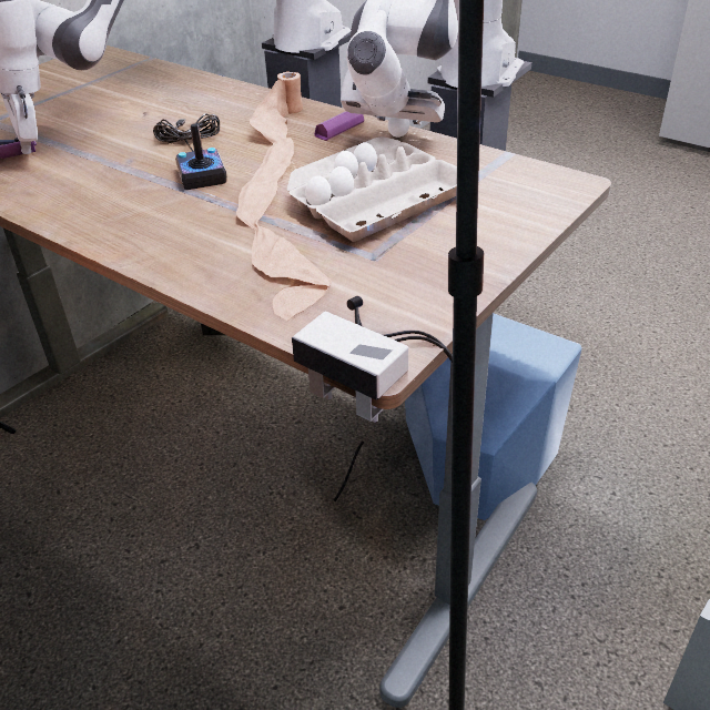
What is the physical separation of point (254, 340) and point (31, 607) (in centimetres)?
105.4

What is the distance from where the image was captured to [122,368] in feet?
8.032

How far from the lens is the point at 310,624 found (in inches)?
69.02

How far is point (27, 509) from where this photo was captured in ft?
6.658

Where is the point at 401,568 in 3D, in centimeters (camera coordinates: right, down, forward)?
(10.6, 49.4, 185.7)

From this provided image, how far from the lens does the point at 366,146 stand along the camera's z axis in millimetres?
1463

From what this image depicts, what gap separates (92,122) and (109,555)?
3.277 ft

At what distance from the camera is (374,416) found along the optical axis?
1088 millimetres

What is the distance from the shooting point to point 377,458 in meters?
2.126

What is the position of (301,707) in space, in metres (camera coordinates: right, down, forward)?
(-0.108, 0.706, 1.609)

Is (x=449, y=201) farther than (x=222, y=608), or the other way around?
(x=222, y=608)

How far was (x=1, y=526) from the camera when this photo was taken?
78.38 inches

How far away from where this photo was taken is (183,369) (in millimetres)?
2435

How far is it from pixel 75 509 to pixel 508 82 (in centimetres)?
147.2

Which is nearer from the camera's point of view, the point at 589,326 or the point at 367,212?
the point at 367,212

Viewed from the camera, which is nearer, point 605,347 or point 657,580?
point 657,580

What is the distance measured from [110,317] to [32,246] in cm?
47.6
